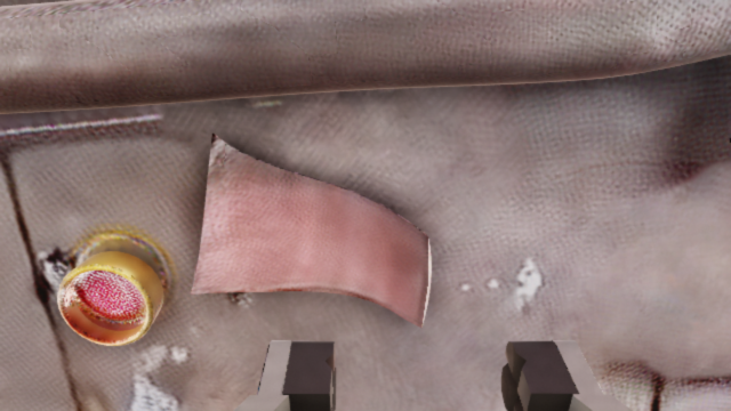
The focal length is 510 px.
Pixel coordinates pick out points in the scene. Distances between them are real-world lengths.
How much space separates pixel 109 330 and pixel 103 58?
104 millimetres

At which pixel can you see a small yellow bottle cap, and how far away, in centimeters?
(99,297), 18.3 centimeters

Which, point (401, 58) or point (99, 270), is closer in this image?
point (401, 58)

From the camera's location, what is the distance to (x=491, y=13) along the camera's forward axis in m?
0.125

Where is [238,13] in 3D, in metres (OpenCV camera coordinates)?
(-0.032, -0.048, 0.127)

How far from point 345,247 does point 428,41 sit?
3.05 inches

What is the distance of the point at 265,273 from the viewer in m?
0.175

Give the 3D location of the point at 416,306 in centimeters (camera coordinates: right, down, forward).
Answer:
(1.7, 3.3, 16.5)

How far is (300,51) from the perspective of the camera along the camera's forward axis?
0.130 meters

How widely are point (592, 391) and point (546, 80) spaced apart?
0.259 feet

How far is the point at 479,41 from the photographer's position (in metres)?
0.127

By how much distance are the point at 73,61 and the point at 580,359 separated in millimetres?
142

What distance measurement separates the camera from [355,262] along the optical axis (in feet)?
0.582

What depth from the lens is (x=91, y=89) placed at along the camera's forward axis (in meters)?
0.134

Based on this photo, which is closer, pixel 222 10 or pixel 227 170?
pixel 222 10

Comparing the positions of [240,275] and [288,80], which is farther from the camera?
[240,275]

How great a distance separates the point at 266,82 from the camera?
135 mm

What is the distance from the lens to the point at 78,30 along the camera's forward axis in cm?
12.9
